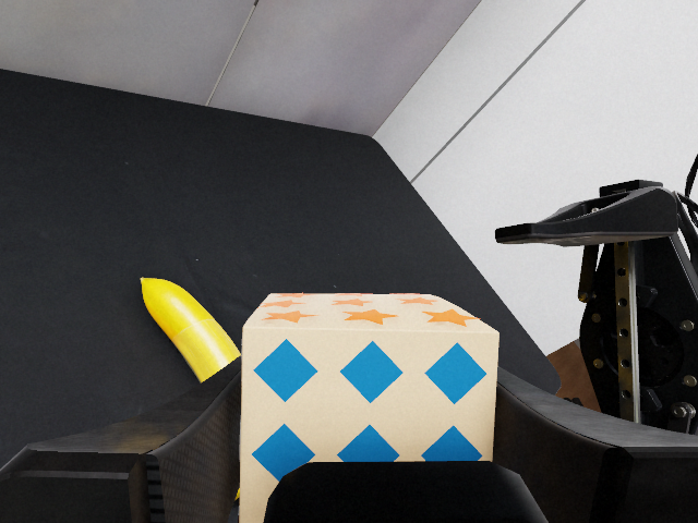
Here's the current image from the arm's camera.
Query: What is the distance between the camera and the spot at [640, 29]?
Result: 24.1 inches
Query: What is the distance between the camera and the yellow banana at [165, 304]?
Result: 12.9 inches
Query: What is the distance between the camera and the spot at [346, 193]?
Result: 26.5 inches
Query: What is the distance between the camera and the spot at [447, 295]?
Result: 26.1 inches
Query: What is the distance between the camera and the spot at [599, 105]?
Result: 25.7 inches
Query: What is the distance between the camera and the spot at [35, 131]?
Result: 15.2 inches
Query: What's the depth of the spot at [540, 95] in this frame?
Result: 27.6 inches
Query: Would you say the spot at [45, 271] sits under 20 inches away from the camera?
Result: yes
